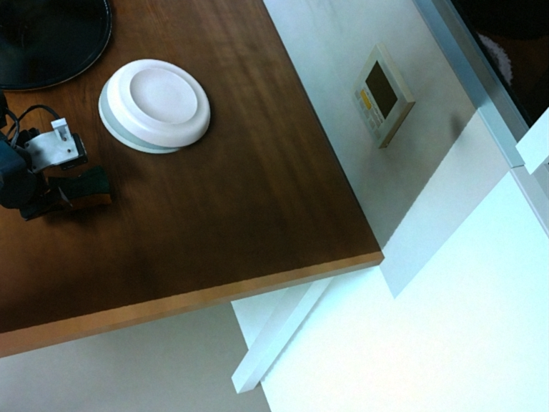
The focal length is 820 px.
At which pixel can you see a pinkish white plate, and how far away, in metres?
(160, 109), 1.378 metres

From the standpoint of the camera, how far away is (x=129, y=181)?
133.2 cm

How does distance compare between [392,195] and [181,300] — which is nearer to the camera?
[181,300]

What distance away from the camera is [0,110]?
1058 mm

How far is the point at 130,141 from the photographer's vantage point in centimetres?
136.0

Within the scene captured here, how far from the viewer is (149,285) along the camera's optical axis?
4.072ft

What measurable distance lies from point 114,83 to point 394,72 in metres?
0.468

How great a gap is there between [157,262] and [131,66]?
14.17 inches

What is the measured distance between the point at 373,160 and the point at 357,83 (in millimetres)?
132

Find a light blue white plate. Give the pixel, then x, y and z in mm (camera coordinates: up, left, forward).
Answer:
(125, 134), at (118, 247, 1356)

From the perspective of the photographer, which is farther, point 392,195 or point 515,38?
point 392,195

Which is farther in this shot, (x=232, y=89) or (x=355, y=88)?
(x=232, y=89)

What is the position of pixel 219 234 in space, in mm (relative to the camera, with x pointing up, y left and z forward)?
(-47, 90, 1325)

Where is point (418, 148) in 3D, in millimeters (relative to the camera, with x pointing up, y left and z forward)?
(88, -221, 1254)

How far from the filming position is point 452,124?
1170mm

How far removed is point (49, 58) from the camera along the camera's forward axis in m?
1.413

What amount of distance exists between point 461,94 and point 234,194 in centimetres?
42.6

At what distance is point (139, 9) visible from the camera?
154.5 centimetres

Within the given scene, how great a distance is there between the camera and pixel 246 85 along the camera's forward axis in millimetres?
1517
